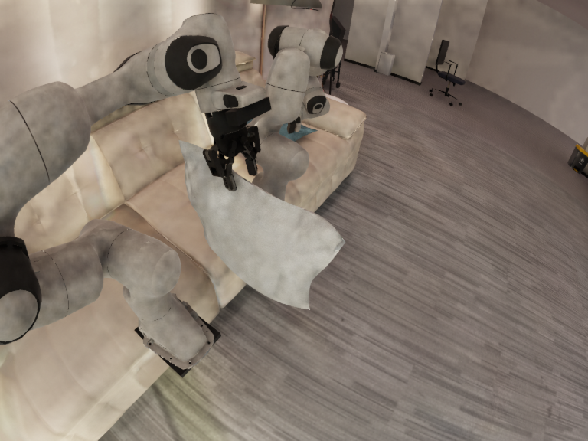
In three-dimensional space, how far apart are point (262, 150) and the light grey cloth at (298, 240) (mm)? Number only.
332

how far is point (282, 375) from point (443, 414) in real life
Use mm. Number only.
759

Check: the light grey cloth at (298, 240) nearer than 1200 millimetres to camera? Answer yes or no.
yes

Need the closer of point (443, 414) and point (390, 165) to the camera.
point (443, 414)

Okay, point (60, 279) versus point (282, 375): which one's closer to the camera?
point (60, 279)

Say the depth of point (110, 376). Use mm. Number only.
675

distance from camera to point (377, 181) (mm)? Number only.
2109

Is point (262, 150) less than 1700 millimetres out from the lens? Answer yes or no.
yes

